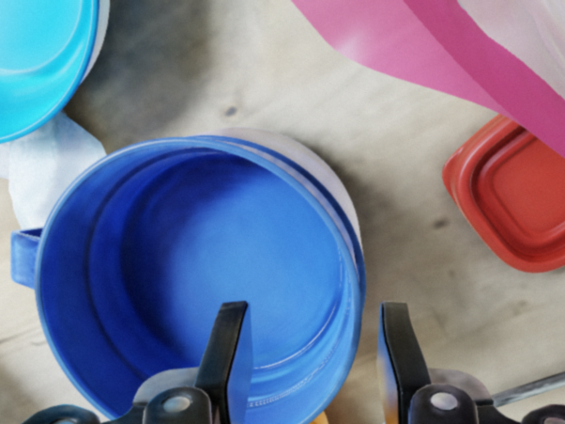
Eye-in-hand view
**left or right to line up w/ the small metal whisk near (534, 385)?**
right

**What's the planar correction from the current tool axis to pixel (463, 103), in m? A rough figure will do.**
right 0.06 m / up 0.04 m

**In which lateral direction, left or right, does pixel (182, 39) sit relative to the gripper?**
left

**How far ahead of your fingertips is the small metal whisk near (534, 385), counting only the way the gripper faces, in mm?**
around 87 mm

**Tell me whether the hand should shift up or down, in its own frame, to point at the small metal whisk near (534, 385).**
down

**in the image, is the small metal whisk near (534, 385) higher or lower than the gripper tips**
lower

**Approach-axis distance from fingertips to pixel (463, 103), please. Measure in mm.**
around 99 mm

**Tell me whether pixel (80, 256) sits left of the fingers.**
yep

